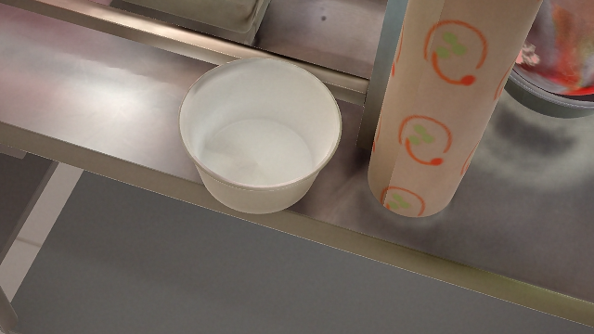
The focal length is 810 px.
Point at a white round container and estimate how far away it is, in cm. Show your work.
Position in the image: (238, 130)
Endpoints: (210, 192), (299, 67)
Size in the image = √((299 − 210)² + (192 − 67)²) = 153 px
Actual size ≈ 14.2 cm
Distance = focal length × actual size / size in the image = 810 × 14.2 / 153 = 75.2 cm
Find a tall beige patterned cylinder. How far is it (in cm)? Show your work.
Position in the image: (423, 163)
Endpoints: (390, 71), (490, 116)
Size in the image = √((490 − 390)² + (116 − 71)²) = 110 px
Actual size ≈ 8.5 cm
Distance = focal length × actual size / size in the image = 810 × 8.5 / 110 = 62.6 cm
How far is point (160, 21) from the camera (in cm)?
78.3
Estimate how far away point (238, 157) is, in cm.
77.0
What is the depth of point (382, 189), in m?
0.727
